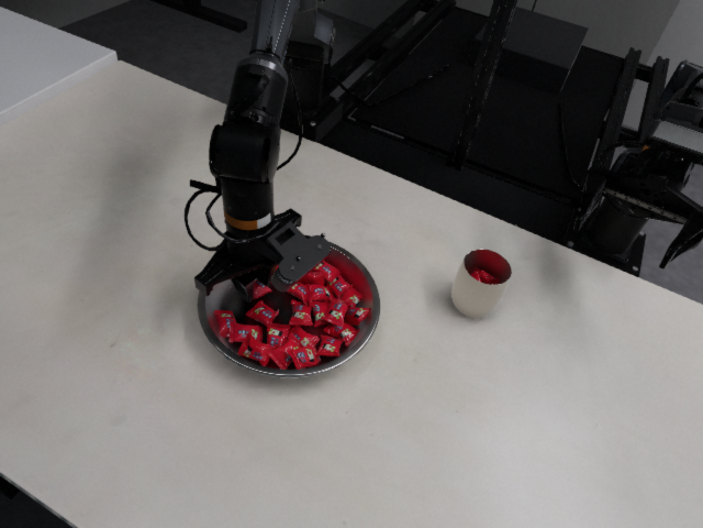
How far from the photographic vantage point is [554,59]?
126.2 centimetres

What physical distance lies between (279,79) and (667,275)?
1.851 meters

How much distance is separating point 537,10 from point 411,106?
1.177 meters

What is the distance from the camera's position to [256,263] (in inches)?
26.01

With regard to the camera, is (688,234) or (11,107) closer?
(688,234)

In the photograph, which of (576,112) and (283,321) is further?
(576,112)

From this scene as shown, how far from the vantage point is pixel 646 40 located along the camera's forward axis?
193.7cm

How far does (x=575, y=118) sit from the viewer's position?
123.3cm

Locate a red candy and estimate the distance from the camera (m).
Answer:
[326,345], 0.692 m

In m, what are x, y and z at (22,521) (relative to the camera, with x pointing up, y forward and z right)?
(-0.567, 1.212, -0.724)

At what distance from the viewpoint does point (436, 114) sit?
118.0 centimetres

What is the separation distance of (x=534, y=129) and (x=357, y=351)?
755mm

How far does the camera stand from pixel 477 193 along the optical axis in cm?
98.9

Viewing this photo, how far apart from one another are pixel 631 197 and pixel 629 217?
0.135 m

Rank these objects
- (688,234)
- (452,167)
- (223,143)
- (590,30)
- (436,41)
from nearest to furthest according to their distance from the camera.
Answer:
1. (223,143)
2. (688,234)
3. (452,167)
4. (436,41)
5. (590,30)

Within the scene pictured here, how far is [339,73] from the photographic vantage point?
3.958 feet

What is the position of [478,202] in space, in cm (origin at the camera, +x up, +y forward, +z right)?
(10.7, 97.1, 22.4)

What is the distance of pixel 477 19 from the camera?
5.034ft
